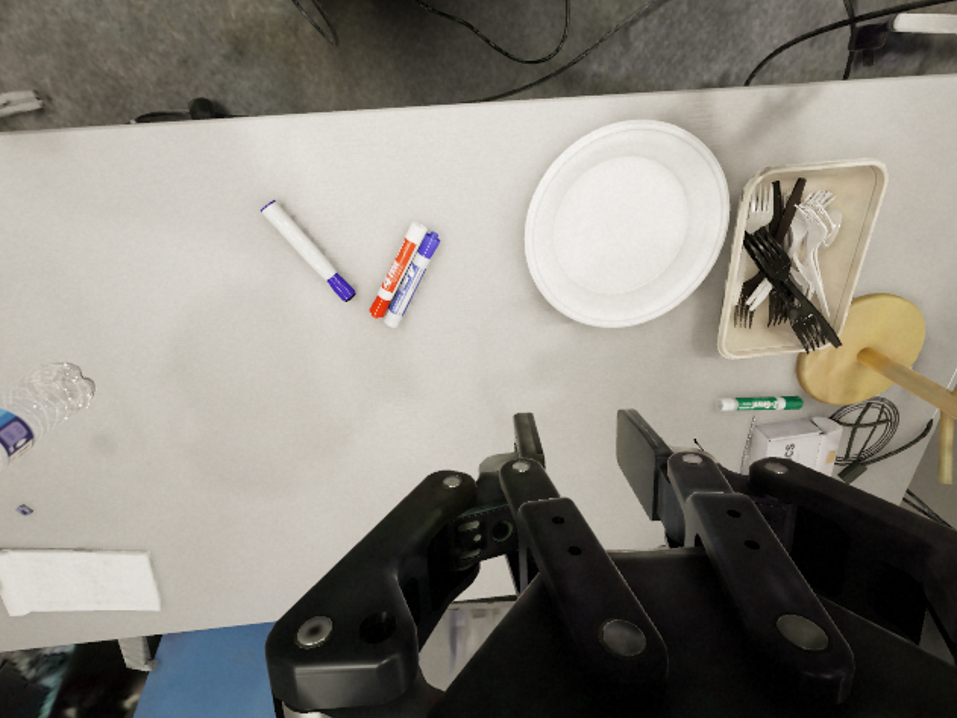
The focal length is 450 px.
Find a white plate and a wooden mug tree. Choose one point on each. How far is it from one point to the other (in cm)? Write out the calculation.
White plate: pixel (657, 204), depth ≈ 50.7 cm
Wooden mug tree: pixel (883, 352), depth ≈ 60.5 cm
Gap in the image plane ≈ 38.0 cm
Depth gap = 60.5 - 50.7 = 9.8 cm
Total distance = sqrt(gap in the image plane^2 + depth gap^2) = sqrt(38.0^2 + 9.8^2) = 39.2 cm
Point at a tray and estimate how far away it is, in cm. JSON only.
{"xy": [847, 176], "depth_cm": 49.3}
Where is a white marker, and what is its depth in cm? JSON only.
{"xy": [288, 228], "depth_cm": 47.3}
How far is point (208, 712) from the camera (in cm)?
85.4
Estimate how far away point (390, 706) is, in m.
0.07
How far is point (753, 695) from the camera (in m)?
0.06
